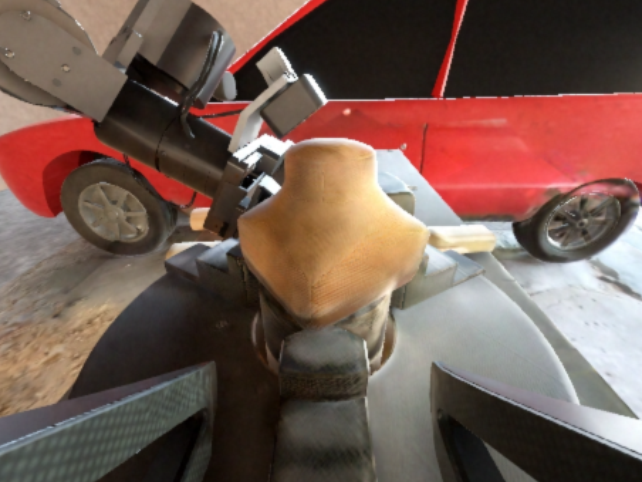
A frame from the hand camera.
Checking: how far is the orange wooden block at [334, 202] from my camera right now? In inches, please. 3
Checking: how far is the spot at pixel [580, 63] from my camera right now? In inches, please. 49
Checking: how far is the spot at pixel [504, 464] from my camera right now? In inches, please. 3
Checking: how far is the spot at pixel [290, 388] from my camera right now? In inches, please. 3
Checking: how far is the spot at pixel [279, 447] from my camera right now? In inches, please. 3
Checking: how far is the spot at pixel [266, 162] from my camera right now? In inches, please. 10
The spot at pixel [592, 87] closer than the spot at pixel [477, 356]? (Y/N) N
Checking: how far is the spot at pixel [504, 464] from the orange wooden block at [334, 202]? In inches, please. 3
